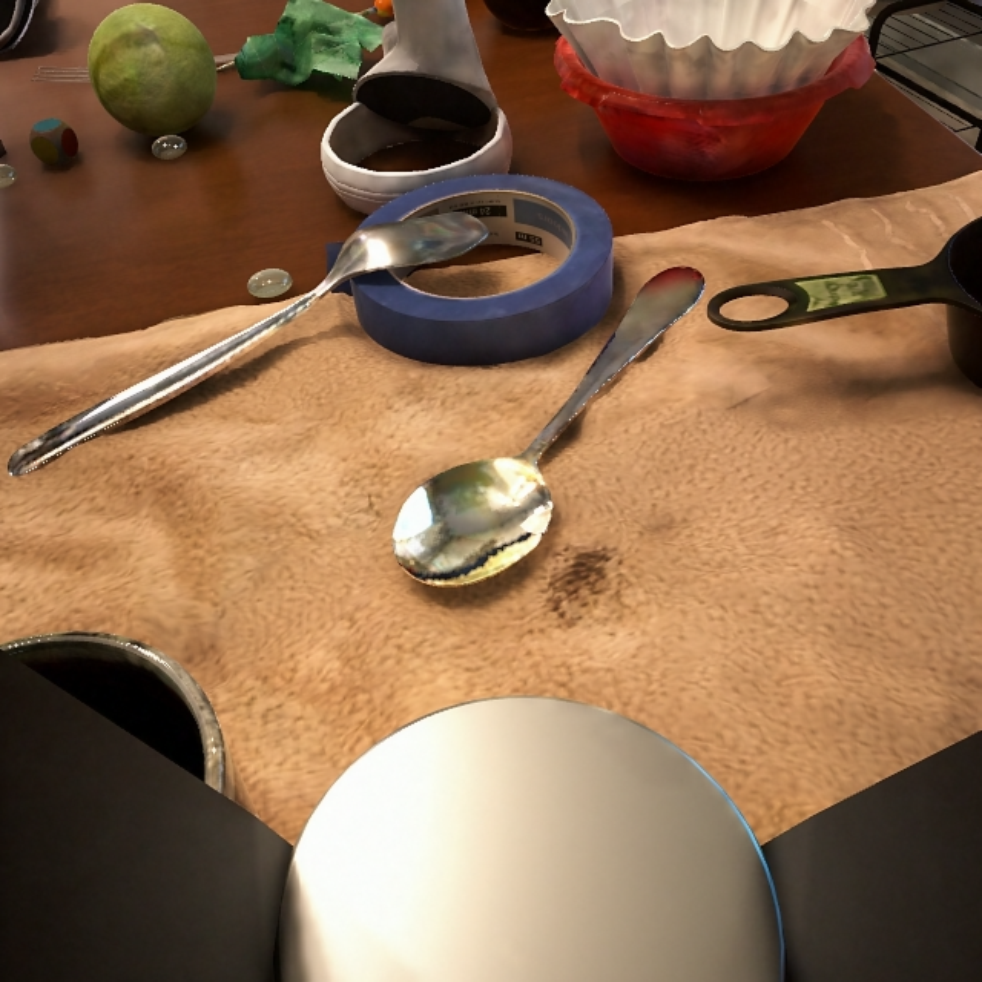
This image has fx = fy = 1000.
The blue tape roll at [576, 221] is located 14 in from the end effector's fingertips.
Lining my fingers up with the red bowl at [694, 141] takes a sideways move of 4 in right.
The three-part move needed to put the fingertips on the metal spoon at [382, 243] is 2 in left, 2 in up and 12 in forward.
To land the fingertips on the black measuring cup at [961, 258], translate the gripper 7 in right, 2 in up and 11 in forward.
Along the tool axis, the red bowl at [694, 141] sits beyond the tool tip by 15 in.
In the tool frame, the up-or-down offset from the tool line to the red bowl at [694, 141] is 4 in up.
